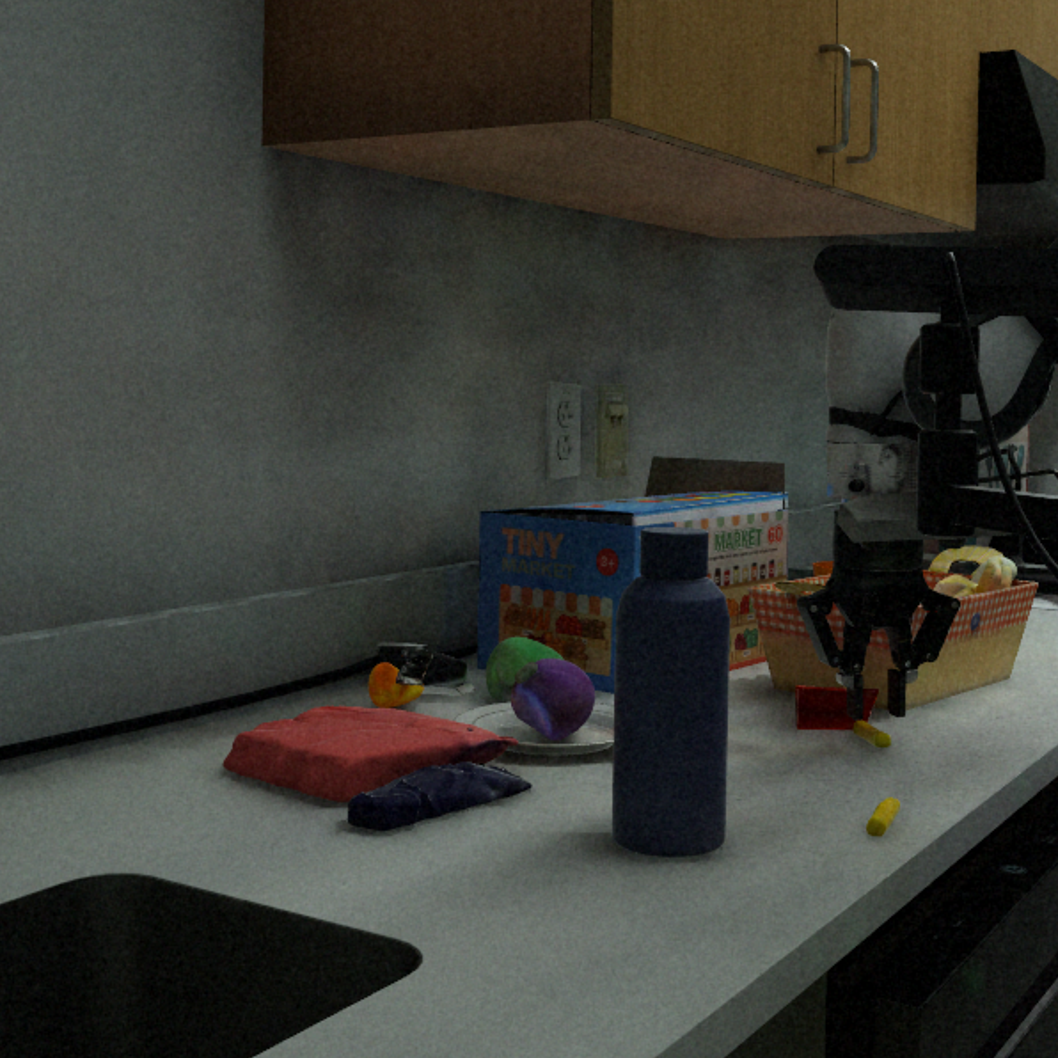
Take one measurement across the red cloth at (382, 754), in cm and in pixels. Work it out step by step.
Actual span ~ 20.1 cm
Edge pixels: (227, 754), (500, 754)
Apparent span = 500 - 227 = 273 px
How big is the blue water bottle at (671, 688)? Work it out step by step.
Actual span ~ 17.0 cm
Edge pixels: (668, 857), (673, 580)
Apparent span = sqrt((673 - 668)**2 + (857 - 580)**2) = 277 px
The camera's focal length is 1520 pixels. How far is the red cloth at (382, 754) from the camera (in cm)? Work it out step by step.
Distance = focal length * actual span / apparent span = 1520 * 20.1 / 273 = 111.9 cm
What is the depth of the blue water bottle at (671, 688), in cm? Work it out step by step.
Distance = focal length * actual span / apparent span = 1520 * 17.0 / 277 = 93.3 cm
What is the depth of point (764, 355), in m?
2.284
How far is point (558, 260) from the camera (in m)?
1.784
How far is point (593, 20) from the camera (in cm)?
118.4
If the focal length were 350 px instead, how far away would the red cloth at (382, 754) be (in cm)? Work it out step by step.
Distance = focal length * actual span / apparent span = 350 * 20.1 / 273 = 25.8 cm
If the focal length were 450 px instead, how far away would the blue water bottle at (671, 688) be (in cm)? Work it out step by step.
Distance = focal length * actual span / apparent span = 450 * 17.0 / 277 = 27.6 cm
